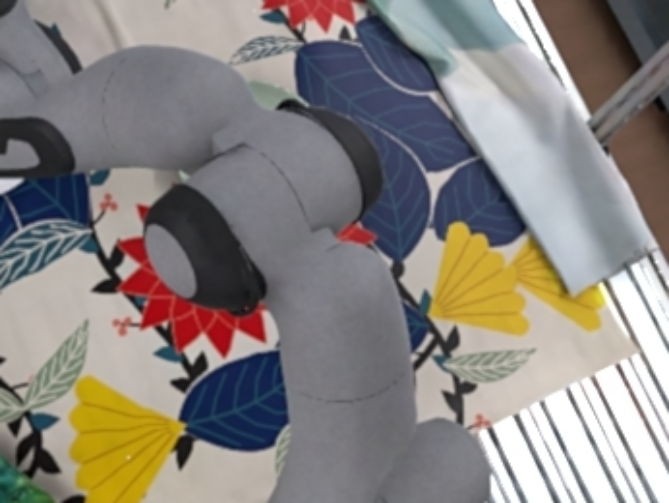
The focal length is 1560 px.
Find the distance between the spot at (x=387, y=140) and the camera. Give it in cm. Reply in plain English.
That's 198 centimetres.
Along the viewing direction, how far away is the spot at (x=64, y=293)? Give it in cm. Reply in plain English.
About 179 centimetres.
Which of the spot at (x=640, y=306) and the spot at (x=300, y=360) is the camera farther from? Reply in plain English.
Farther: the spot at (x=640, y=306)
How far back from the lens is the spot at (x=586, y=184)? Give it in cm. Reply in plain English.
Close to 202 centimetres.
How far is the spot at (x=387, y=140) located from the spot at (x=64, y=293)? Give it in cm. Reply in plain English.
Close to 46 centimetres.
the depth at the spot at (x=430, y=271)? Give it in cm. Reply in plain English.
It's 194 centimetres away.
